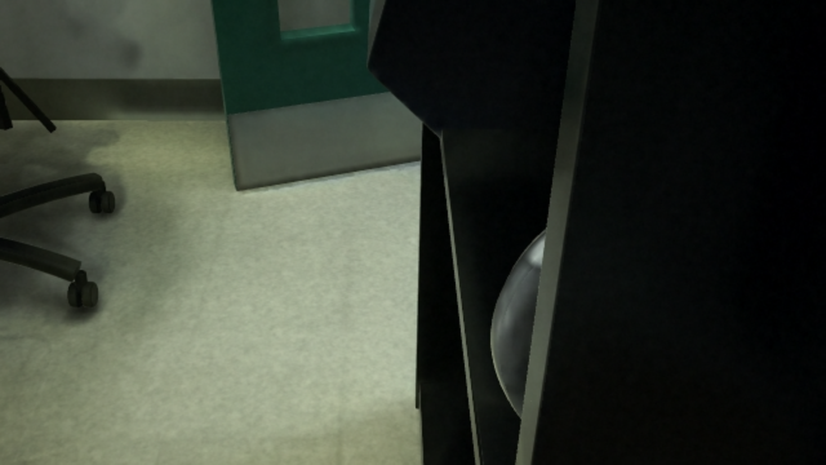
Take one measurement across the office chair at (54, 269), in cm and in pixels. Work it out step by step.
Actual span ≈ 21.4 cm
Endpoints: (5, 237), (98, 298)
Span in pixels = √((98 - 5)² + (298 - 237)²) = 111 px
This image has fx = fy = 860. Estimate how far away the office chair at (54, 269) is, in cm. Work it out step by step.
Depth = focal length · actual span / span in pixels = 860 · 21.4 / 111 = 165.8 cm
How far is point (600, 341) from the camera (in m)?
0.284
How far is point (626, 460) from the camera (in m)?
0.321
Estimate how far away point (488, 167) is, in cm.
84.2
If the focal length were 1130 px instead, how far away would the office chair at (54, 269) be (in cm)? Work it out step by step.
Depth = focal length · actual span / span in pixels = 1130 · 21.4 / 111 = 217.9 cm
